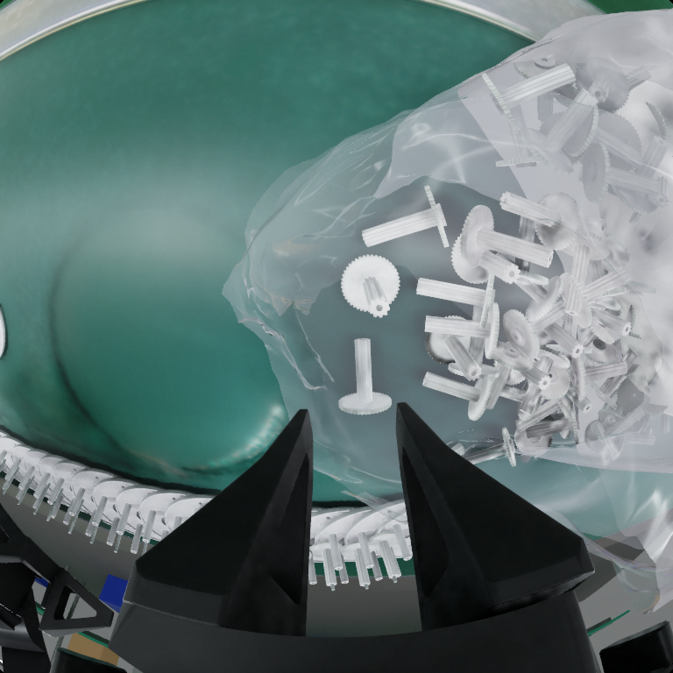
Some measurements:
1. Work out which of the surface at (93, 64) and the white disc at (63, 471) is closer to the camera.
The surface at (93, 64)
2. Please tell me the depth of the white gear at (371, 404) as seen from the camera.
Roughly 122 mm
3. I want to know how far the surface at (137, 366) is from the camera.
Roughly 131 mm
